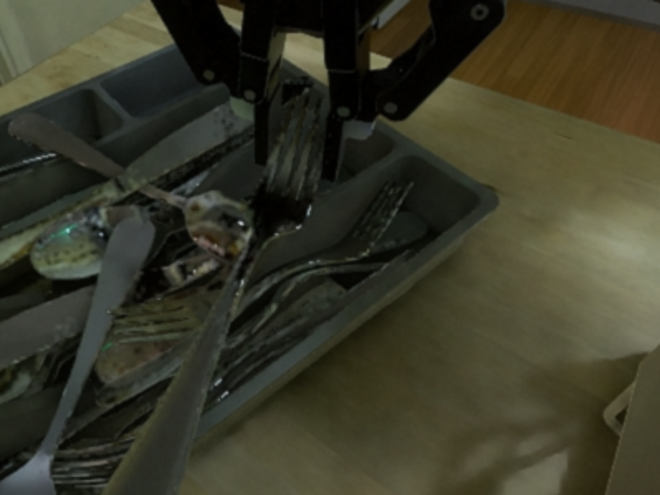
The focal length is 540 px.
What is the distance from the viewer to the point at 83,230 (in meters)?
0.279

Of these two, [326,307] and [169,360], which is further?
[326,307]

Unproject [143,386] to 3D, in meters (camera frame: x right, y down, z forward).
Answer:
(-0.082, 0.060, 0.230)

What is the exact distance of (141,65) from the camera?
368 millimetres

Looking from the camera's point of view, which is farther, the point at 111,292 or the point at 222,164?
the point at 222,164

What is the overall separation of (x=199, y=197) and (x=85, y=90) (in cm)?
13.8

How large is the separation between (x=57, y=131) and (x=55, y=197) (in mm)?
41

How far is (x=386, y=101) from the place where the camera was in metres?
0.208

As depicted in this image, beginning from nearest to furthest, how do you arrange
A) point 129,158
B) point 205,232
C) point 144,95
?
point 205,232
point 129,158
point 144,95

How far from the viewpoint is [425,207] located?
0.334m

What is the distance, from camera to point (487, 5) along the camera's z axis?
0.567 feet

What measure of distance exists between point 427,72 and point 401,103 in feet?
0.054

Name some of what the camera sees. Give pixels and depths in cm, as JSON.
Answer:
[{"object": "knife", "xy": [210, 126], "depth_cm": 30.1}, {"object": "spoon", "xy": [76, 240], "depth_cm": 27.4}]

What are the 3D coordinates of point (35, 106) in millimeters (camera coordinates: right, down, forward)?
(-201, -96, 329)

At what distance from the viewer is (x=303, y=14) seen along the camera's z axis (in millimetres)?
189

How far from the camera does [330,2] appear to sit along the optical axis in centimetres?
17.7

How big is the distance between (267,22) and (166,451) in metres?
0.150

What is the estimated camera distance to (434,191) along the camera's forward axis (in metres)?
0.322
